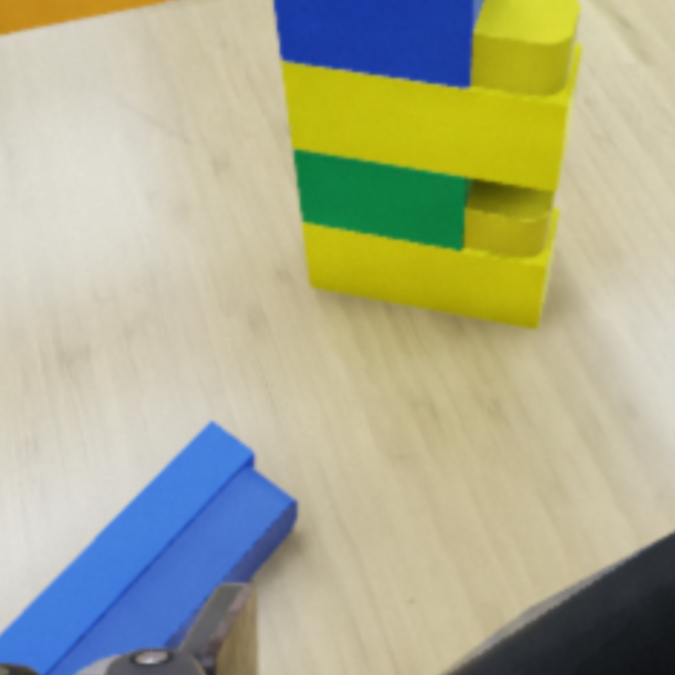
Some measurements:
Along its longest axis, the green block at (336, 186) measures 63 mm.
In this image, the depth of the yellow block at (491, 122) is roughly 352 mm.
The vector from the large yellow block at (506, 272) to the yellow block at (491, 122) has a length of 72 mm.
